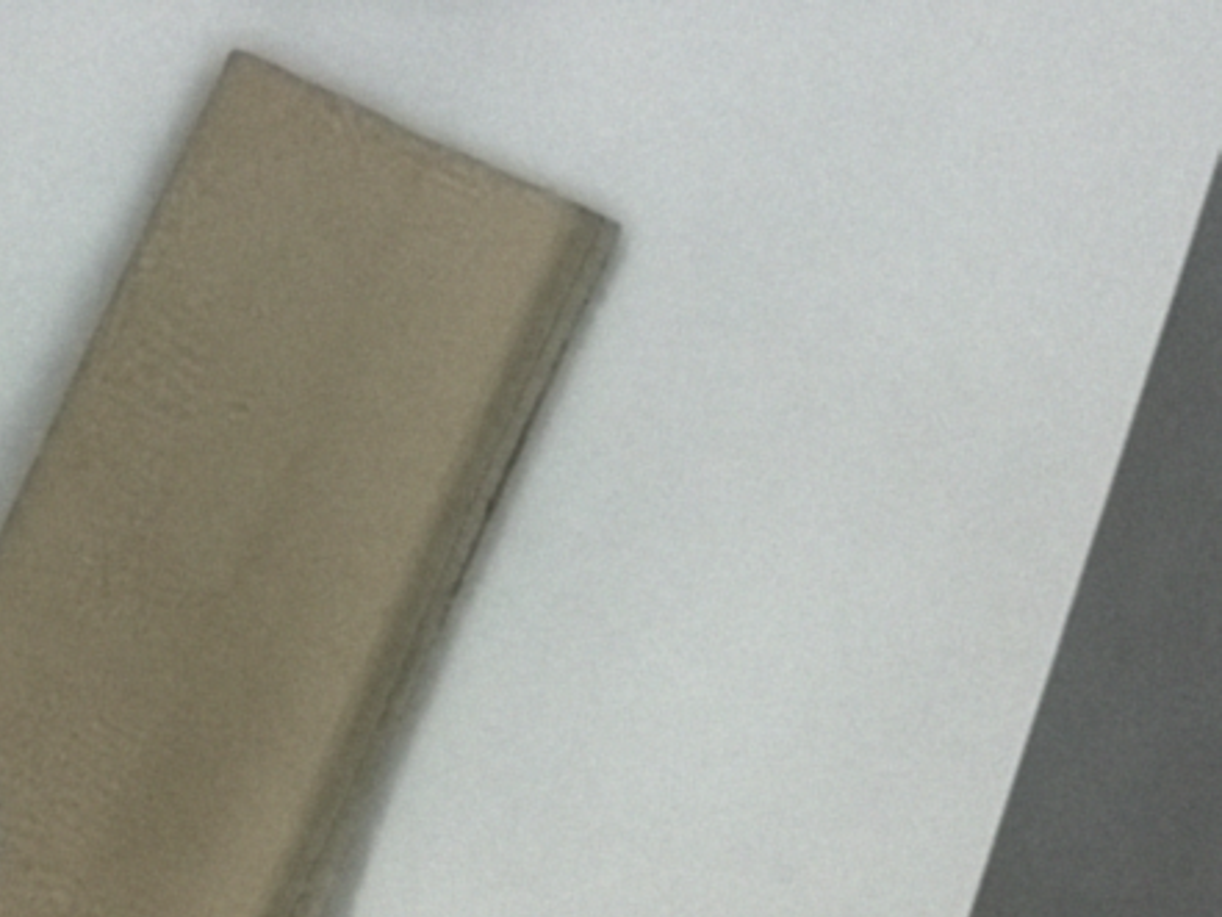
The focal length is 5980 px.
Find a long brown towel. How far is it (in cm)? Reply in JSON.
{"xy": [128, 702], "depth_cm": 224.8}
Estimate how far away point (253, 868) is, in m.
2.242
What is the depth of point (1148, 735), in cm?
309.8
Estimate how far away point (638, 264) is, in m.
2.317
